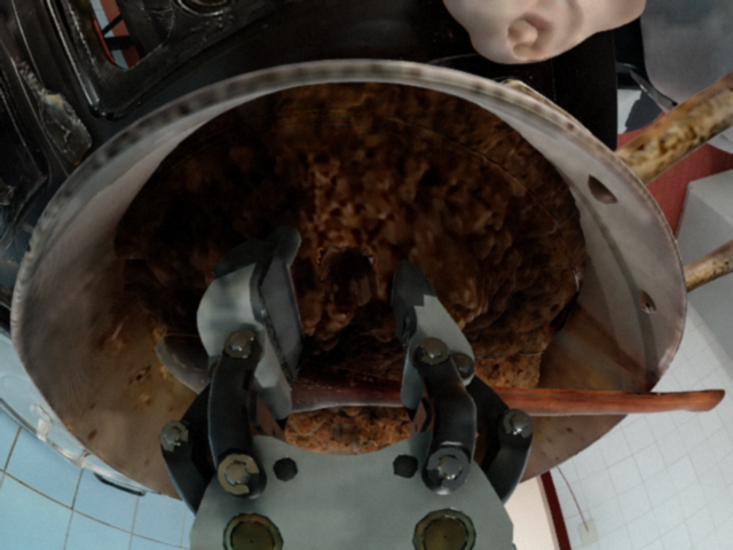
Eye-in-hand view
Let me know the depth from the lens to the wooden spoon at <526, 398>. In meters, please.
approx. 0.132 m
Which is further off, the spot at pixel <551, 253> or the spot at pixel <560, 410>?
the spot at pixel <551, 253>
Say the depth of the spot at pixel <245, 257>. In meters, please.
approx. 0.087 m
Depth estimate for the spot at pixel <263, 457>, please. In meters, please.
approx. 0.060 m
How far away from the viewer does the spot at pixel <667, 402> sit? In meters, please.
approx. 0.110 m
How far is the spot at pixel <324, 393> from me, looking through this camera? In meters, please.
approx. 0.148 m
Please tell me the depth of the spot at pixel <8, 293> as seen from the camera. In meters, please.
approx. 0.108 m
